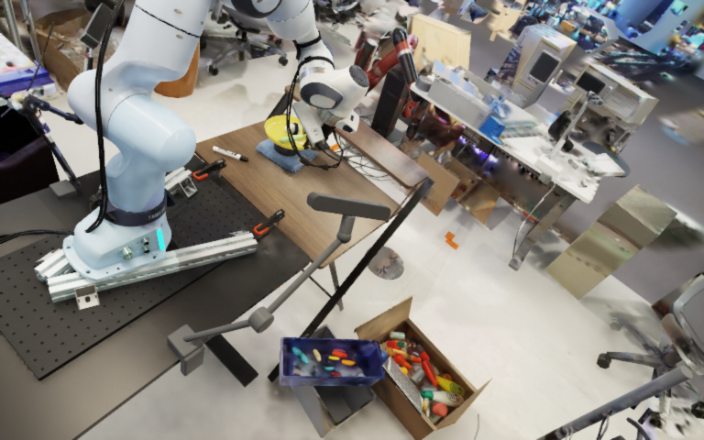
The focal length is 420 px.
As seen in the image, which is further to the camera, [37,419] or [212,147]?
[212,147]

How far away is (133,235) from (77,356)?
0.864ft

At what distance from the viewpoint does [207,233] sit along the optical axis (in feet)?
3.749

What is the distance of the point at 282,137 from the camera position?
137.5 cm

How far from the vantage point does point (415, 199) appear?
58.84 inches

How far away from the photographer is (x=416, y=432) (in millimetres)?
1656

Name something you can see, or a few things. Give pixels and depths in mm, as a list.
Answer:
- blue towel (263, 148): 1478 mm

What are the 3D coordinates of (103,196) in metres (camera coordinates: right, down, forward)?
(-0.495, -0.046, 0.838)

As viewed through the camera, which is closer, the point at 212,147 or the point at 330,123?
the point at 330,123

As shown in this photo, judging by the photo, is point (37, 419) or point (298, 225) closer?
point (37, 419)

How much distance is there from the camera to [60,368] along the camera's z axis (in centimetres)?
83.6

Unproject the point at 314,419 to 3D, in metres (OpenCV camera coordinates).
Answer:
(-0.138, 0.741, 1.566)

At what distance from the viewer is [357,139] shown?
4.935 ft

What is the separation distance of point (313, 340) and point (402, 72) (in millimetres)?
1871

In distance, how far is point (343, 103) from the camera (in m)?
1.141

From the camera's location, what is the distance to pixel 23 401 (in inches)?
30.76

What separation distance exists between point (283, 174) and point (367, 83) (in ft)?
1.592

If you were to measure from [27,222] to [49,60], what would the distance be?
74.07 inches
